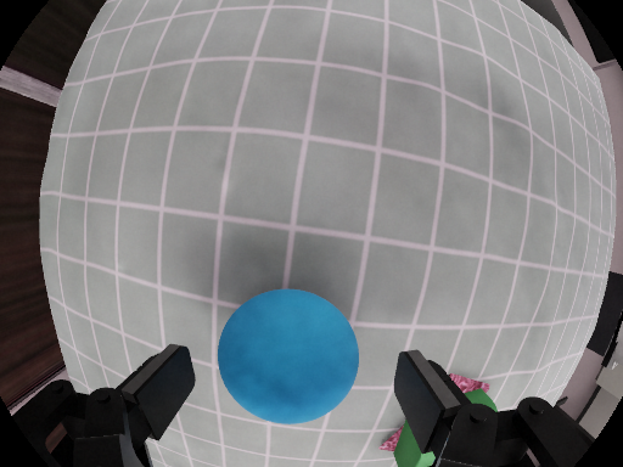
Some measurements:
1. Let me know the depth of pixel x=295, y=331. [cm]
7.5
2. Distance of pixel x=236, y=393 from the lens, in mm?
71
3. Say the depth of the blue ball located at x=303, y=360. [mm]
69
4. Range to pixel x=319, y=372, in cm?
6.9
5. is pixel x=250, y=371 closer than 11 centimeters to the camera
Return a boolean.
True
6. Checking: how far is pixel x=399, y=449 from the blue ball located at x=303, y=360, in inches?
6.0
